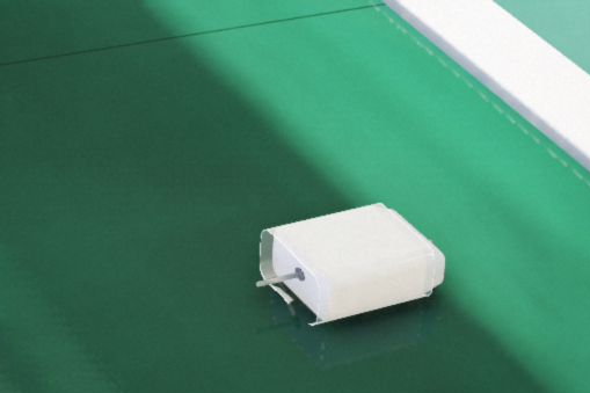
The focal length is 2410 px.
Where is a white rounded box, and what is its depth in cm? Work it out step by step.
Position in the image: (376, 252)
Endpoints: (257, 285), (432, 241)
Apparent size = sqrt((432 - 257)^2 + (285 - 241)^2) = 180 px
Physical size ≈ 6.5 cm
Depth = focal length * physical size / apparent size = 2410 * 6.5 / 180 = 87.0 cm
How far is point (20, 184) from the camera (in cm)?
89.2
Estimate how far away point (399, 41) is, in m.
1.020
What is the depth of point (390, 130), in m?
0.951
